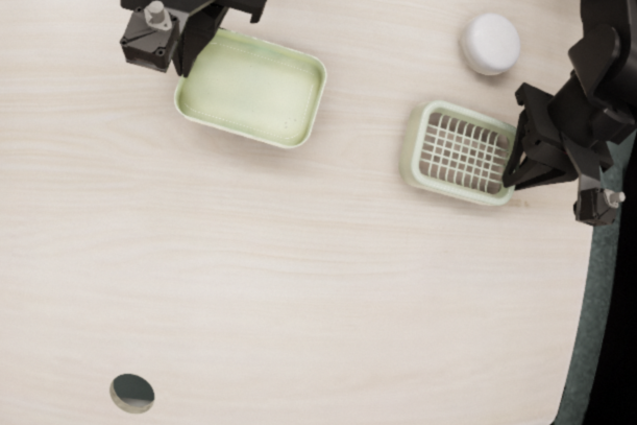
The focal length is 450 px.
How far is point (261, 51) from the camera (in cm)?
38.6
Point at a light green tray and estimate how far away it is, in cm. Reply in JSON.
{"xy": [263, 95], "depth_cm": 39.1}
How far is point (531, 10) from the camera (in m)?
0.47
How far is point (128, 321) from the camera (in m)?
0.41
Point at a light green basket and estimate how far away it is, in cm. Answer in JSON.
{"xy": [412, 149], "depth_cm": 41.8}
